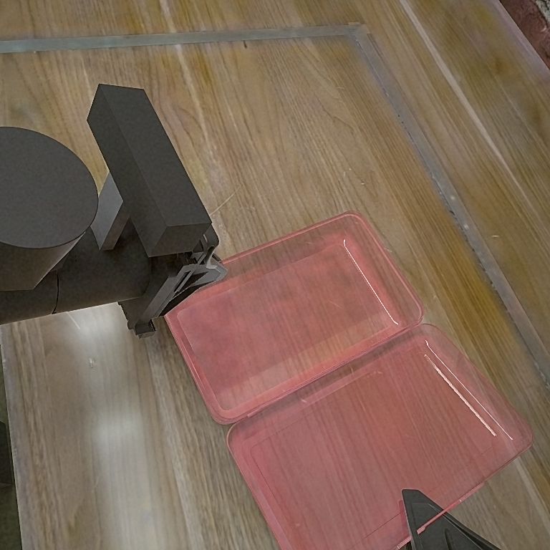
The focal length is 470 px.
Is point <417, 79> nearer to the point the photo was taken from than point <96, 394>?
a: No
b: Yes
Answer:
a
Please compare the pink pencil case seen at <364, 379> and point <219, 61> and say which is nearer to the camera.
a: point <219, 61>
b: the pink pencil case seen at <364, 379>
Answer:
b
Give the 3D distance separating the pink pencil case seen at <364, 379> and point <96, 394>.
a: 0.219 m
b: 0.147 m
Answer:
a
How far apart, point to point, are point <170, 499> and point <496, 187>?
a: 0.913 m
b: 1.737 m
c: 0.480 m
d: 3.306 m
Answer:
c
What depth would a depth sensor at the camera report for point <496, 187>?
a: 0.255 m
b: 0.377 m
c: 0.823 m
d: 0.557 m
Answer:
d
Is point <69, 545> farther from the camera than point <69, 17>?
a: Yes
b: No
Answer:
b
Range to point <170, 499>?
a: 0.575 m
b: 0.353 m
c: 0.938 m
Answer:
b
